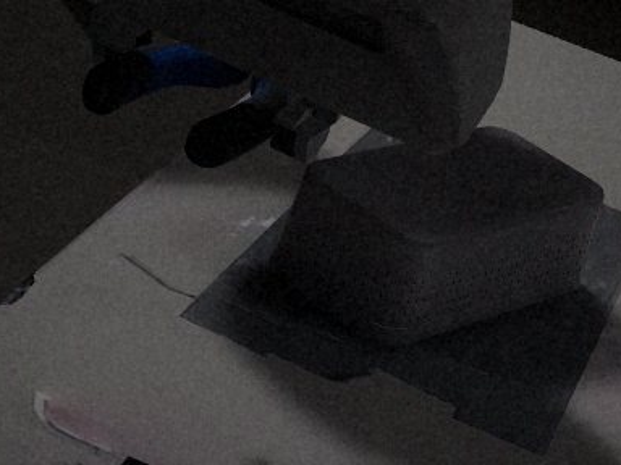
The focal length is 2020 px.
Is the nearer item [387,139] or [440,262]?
[440,262]

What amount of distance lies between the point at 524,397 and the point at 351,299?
0.302ft

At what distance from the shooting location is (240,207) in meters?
1.03

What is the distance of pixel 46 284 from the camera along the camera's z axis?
0.90 m

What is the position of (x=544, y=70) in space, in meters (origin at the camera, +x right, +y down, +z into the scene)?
(0.154, -0.107, 1.336)

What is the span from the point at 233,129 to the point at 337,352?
0.27 meters

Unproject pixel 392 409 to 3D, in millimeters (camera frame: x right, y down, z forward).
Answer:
(36, 78, 891)

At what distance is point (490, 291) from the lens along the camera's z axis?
0.98m

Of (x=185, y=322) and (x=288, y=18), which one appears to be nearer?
(x=288, y=18)

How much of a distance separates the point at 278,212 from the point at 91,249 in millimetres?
126

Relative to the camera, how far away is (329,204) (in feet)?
3.09

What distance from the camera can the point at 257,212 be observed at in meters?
1.03

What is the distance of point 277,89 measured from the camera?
2.332 feet

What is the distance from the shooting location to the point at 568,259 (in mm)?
1025

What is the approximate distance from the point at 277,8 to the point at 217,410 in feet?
0.87

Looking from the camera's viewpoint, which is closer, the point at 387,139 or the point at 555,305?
the point at 555,305

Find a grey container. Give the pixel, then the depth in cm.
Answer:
(542,212), 98.5 cm

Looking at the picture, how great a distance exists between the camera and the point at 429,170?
3.244 feet
